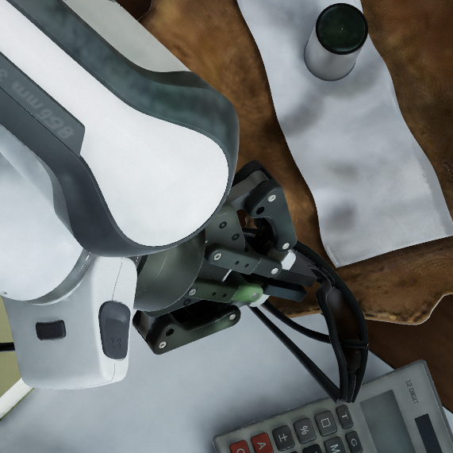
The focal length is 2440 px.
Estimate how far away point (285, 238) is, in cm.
142.2
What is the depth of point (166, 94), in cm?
114.7
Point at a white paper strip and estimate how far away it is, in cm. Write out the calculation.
Location: (353, 163)
Edge pixels: (284, 137), (396, 97)
Size in pixels = √((396 − 284)² + (137 − 97)²) = 119 px
Real size ≈ 7.9 cm
Depth = focal length × real size ÷ size in pixels = 2440 × 7.9 ÷ 119 = 162.0 cm
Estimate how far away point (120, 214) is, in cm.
115.9
